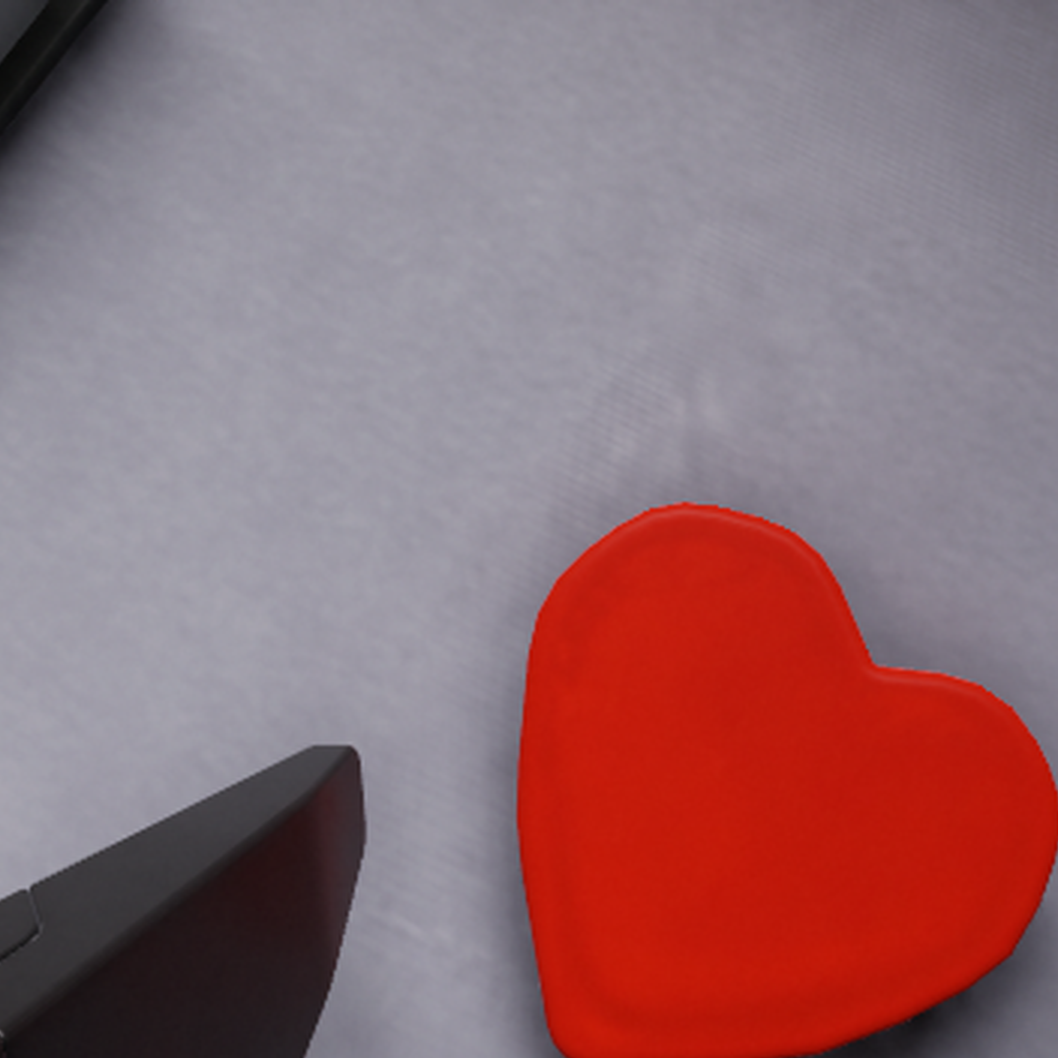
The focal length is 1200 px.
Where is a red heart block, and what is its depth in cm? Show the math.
Location: (773, 864)
Endpoints: (778, 523), (797, 1057)
Apparent size = √((797 − 778)² + (1057 − 523)²) = 534 px
Real size ≈ 5.2 cm
Depth = focal length × real size / apparent size = 1200 × 5.2 / 534 = 11.7 cm
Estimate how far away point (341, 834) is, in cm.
10.3
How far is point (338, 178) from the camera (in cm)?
14.9
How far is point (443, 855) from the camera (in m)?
0.133
